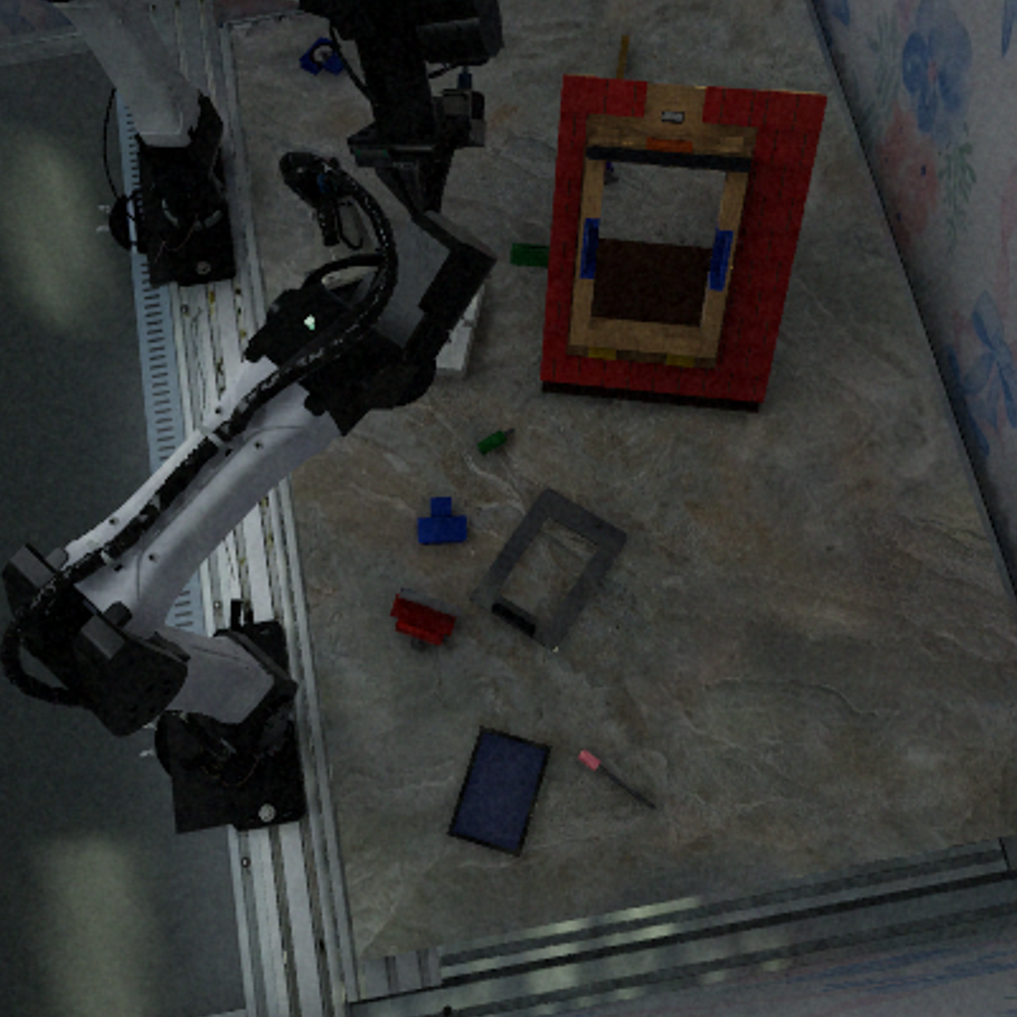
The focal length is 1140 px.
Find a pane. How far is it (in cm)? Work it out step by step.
Location: (508, 759)
Opposite edges: (483, 846), (516, 735)
Apparent span = sqrt((516 - 483)**2 + (846 - 735)**2) = 116 px
Physical span ~ 10.9 cm
Depth = focal length * physical span / apparent span = 1140 * 10.9 / 116 = 107.1 cm
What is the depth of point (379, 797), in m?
1.088
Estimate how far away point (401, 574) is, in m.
1.157
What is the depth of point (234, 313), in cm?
126.1
